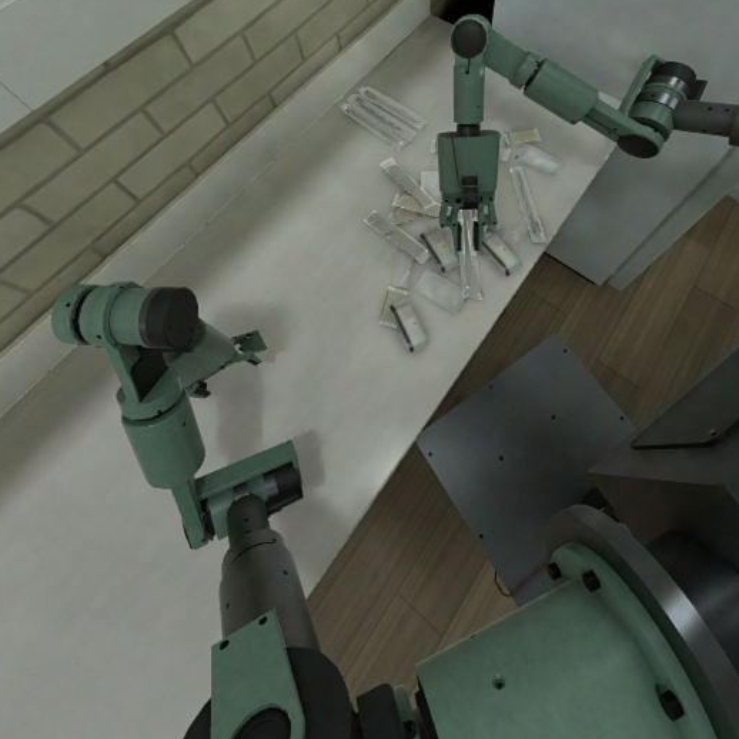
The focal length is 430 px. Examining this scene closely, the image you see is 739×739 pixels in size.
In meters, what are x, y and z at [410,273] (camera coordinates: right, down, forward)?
(0.088, -0.215, 0.812)

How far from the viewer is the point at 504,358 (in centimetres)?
166.3

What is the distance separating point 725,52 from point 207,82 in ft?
3.158

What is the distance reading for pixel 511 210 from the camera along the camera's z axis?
80.2cm

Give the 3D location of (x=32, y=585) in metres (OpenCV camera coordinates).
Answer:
(-0.484, 0.265, 0.834)

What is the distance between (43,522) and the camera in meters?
0.846

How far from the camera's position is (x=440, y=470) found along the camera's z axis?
1300 mm

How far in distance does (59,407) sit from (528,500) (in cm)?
107.3

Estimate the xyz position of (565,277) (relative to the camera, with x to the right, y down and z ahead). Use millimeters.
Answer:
(828, -430, 1663)

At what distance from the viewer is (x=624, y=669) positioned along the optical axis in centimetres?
28.0

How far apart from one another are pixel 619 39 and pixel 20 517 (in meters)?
1.411

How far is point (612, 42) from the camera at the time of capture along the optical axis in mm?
711

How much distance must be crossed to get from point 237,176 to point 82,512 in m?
0.630

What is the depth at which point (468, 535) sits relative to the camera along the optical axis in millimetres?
1616

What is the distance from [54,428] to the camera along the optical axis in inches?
34.16

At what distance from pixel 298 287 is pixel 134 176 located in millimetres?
336

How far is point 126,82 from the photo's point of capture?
56.8 cm

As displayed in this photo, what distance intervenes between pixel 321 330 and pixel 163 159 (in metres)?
0.410
